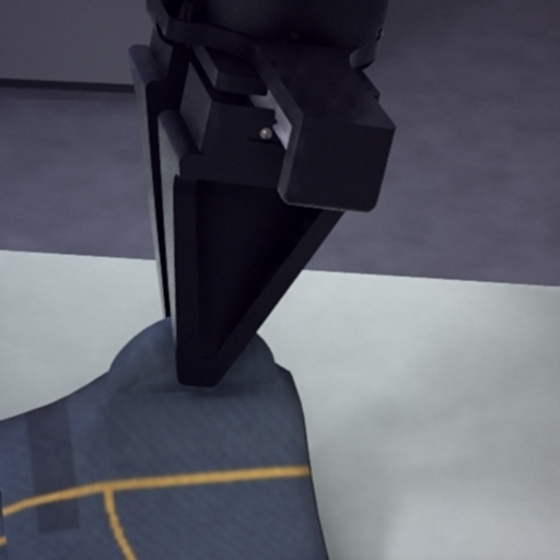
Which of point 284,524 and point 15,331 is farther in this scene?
point 15,331

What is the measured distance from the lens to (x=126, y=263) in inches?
25.94

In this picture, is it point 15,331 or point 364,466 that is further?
point 15,331

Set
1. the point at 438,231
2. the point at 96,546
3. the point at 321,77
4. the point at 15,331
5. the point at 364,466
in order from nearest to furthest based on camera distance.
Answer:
the point at 321,77 < the point at 96,546 < the point at 364,466 < the point at 15,331 < the point at 438,231

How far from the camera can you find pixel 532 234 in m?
2.065

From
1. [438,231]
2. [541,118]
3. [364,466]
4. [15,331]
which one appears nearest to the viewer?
[364,466]

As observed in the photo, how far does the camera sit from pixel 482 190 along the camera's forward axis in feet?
6.992

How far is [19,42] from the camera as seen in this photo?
7.088ft

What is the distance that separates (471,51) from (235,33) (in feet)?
6.402

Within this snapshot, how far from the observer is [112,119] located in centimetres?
221.5

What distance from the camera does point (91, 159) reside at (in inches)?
84.42

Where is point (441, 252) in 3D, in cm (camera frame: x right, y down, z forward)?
(16.5, -2.8, 203.0)

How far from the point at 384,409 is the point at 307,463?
76 millimetres

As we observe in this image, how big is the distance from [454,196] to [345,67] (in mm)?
1669

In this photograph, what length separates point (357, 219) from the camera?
2072mm

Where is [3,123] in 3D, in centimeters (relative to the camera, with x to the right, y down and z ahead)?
(-30.5, -17.3, 219.8)

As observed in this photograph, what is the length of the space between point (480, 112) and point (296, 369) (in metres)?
1.685

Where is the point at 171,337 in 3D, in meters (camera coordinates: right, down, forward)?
(-0.028, 0.015, 0.519)

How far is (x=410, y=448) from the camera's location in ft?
1.925

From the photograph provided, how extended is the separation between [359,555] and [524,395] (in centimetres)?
9.2

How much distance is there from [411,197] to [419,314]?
147.6cm

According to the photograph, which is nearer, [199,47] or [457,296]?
[199,47]

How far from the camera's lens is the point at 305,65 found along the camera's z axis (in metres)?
0.454
